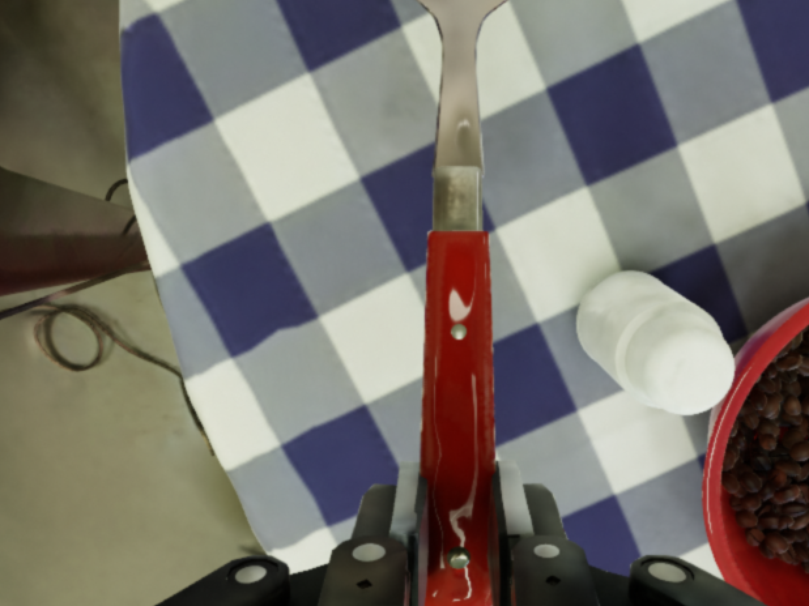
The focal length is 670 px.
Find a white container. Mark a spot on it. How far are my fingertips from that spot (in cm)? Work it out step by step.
Where the fingertips would meet: at (457, 497), depth ≈ 15.6 cm
White container: at (671, 337), depth ≈ 21.5 cm
Ahead = object depth − fingertip depth = 21.5 − 15.6 = 5.9 cm
Right of the fingertips ≈ 6.9 cm
Down from the fingertips ≈ -3.3 cm
Straight-line distance = √(ahead² + right² + down²) = √(5.9² + 6.9² + (-3.3)²) = 9.7 cm
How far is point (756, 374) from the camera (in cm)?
23.2
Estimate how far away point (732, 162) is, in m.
0.274
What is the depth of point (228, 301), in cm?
27.4
